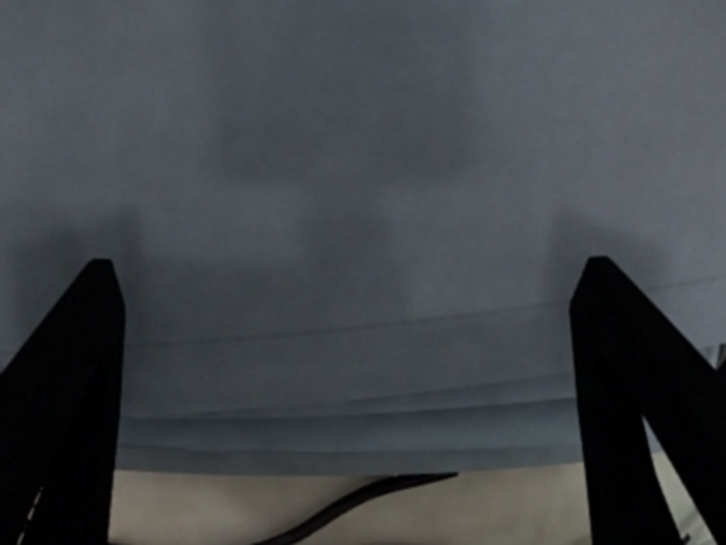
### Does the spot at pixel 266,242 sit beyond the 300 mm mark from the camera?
no

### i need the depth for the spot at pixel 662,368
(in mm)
about 95 mm

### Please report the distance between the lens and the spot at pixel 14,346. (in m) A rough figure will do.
about 0.15 m

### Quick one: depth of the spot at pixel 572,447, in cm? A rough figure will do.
about 19 cm

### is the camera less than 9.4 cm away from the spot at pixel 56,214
no

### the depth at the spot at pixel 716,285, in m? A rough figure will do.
about 0.15 m

